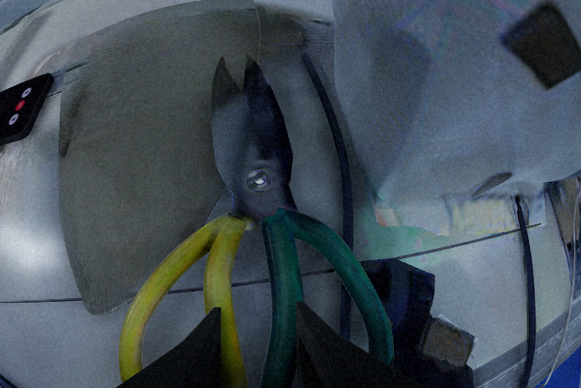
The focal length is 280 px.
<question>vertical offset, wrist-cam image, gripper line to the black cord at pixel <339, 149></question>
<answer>5.7 centimeters up.</answer>
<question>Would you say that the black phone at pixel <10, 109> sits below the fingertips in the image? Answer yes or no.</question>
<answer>No.</answer>
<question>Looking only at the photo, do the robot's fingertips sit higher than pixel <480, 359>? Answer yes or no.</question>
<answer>Yes.</answer>
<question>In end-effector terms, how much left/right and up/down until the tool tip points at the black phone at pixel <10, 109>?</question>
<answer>22.9 centimeters to the left, 10.6 centimeters up.</answer>
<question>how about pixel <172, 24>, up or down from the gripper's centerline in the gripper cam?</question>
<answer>Up.</answer>
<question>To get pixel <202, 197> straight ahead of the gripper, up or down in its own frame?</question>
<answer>Up.</answer>
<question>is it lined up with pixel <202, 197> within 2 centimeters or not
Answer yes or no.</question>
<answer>No.</answer>
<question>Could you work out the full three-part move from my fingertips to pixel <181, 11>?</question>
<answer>7.1 centimeters to the left, 18.0 centimeters up, 19.0 centimeters forward.</answer>
